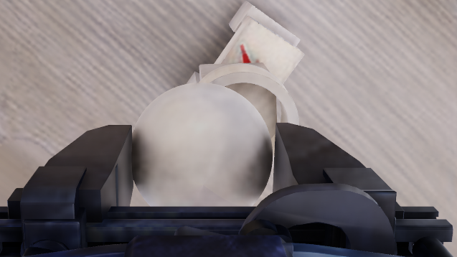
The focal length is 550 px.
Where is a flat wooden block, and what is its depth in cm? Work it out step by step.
Position in the image: (275, 58)
Opposite edges: (231, 39), (287, 76)
Span in the image = sqrt((287 - 231)^2 + (76 - 39)^2) = 67 px
True span ≈ 3.1 cm
Depth = focal length * true span / span in the image = 550 * 3.1 / 67 = 25.4 cm
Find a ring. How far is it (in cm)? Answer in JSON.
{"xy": [287, 110], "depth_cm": 20.2}
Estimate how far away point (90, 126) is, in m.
0.300
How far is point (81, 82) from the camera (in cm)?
29.4
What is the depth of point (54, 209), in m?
0.106
